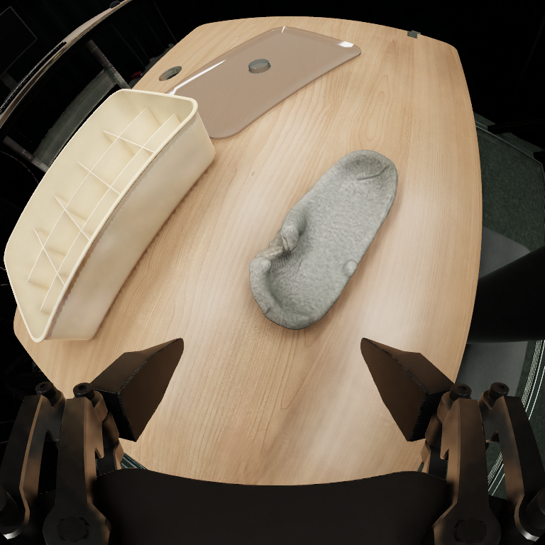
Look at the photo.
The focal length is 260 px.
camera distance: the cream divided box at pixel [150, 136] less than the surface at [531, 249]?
yep
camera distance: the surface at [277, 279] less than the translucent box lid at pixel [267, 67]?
yep
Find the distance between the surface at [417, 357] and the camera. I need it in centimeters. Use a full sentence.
Relative to the camera, the surface at [417, 357] sits at a depth of 8.2 centimeters.
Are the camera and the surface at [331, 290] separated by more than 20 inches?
nope
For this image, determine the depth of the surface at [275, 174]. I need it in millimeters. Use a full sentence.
In this image, the depth of the surface at [275, 174] is roughly 253 millimeters.
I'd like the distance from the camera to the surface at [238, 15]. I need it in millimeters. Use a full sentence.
The surface at [238, 15] lies at roughly 1039 millimeters from the camera.
